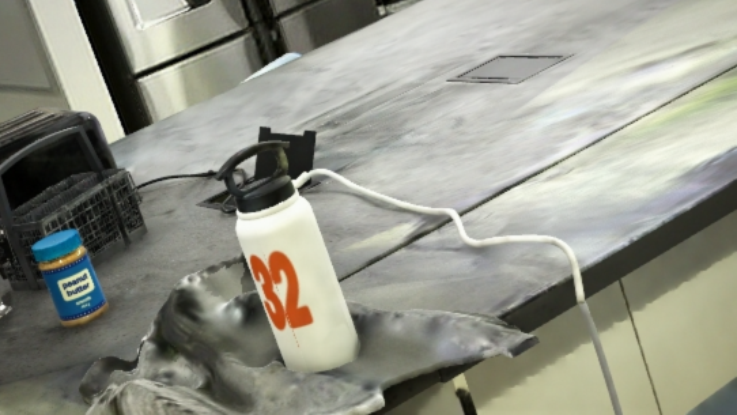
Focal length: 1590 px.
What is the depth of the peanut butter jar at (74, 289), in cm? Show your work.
Real size ≈ 10.5 cm
Edges: (62, 258), (88, 323)
Apparent size = √((88 − 62)² + (323 − 258)²) = 70 px
Distance = focal length × real size ÷ apparent size = 1590 × 10.5 ÷ 70 = 238.5 cm
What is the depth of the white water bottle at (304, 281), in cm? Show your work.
Real size ≈ 8.9 cm
Edges: (261, 298), (334, 271)
Apparent size = √((334 − 261)² + (298 − 271)²) = 78 px
Distance = focal length × real size ÷ apparent size = 1590 × 8.9 ÷ 78 = 181.4 cm
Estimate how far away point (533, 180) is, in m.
2.279
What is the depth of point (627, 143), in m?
2.291
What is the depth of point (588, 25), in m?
3.056
